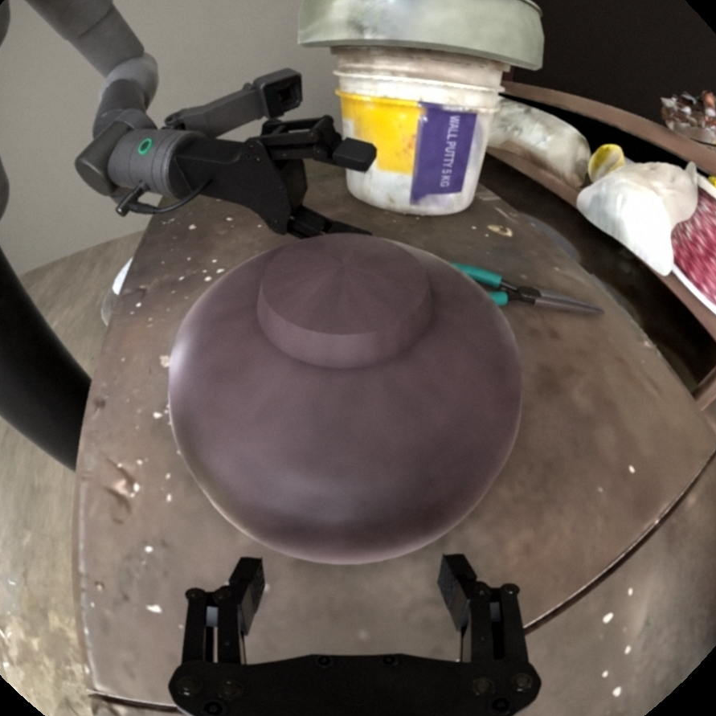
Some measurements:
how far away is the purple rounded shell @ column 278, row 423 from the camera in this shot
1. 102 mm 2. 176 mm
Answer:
1
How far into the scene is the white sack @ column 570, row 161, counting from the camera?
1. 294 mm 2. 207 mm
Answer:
1
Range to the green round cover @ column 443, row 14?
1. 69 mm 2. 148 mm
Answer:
2
